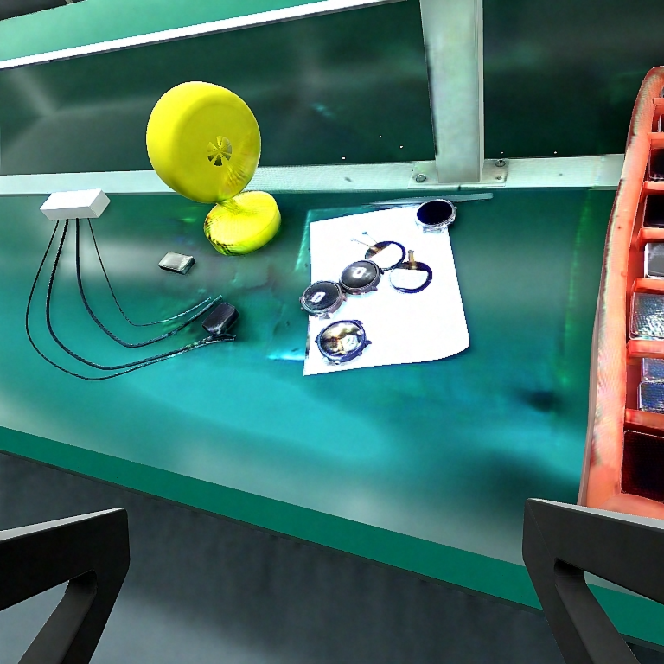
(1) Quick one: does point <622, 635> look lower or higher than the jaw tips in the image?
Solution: Lower.
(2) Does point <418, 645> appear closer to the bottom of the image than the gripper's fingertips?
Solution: Yes.
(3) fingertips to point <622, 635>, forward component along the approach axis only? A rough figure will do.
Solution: 15 cm.
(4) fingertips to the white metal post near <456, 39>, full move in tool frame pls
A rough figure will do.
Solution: Right by 11 cm, then up by 26 cm, then forward by 34 cm.
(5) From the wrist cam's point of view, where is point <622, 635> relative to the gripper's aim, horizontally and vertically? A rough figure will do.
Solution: Right by 17 cm, then down by 15 cm.
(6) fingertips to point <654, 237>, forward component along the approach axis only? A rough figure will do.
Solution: 29 cm.
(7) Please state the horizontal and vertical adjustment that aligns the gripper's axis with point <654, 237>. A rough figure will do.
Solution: Right by 27 cm, then up by 9 cm.
